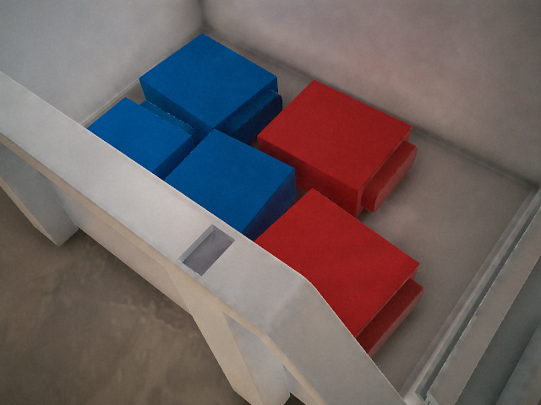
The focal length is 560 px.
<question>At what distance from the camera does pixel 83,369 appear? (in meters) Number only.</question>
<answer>0.159</answer>
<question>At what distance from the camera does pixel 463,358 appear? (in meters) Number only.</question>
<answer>0.104</answer>
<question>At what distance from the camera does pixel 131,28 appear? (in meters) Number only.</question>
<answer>0.207</answer>
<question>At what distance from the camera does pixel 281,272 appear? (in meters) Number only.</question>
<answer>0.084</answer>
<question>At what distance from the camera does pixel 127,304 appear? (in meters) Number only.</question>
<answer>0.170</answer>
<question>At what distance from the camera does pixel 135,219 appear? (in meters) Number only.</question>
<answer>0.091</answer>
